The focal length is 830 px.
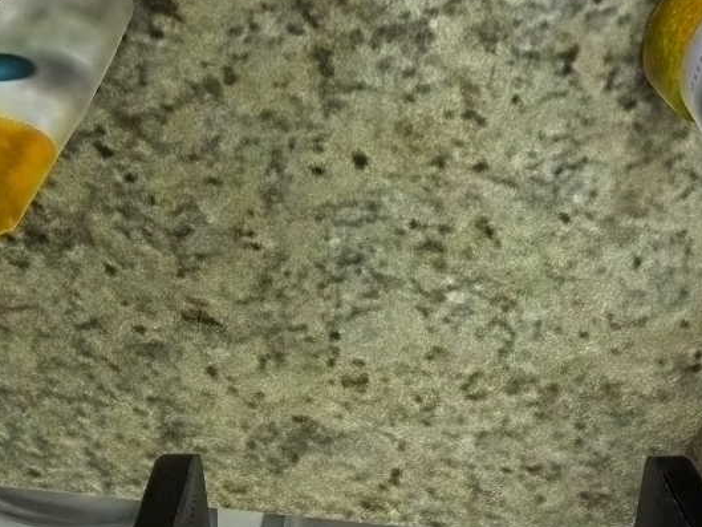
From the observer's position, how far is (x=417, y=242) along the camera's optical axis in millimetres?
350

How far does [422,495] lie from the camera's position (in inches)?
18.46

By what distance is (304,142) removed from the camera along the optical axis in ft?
1.048

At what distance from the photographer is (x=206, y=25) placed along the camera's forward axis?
0.949 ft

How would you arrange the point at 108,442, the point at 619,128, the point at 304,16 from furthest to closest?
the point at 108,442 → the point at 619,128 → the point at 304,16

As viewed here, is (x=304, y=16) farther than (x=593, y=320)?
No

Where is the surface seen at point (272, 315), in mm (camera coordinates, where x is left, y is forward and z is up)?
(36, 380, -24)

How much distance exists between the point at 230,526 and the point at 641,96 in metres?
1.110

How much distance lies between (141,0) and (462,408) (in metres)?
0.247

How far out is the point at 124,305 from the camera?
0.378 m

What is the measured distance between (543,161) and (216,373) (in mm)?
189

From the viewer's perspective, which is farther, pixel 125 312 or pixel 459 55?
pixel 125 312

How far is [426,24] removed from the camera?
0.287m

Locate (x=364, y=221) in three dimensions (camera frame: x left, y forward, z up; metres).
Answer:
(-0.005, 0.343, 0.018)

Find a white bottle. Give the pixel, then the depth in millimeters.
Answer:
[16,45], 237 millimeters

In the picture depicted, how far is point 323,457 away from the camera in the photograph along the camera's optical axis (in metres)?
0.448

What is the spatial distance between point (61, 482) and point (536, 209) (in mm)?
309

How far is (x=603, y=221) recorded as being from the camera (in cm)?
34.0
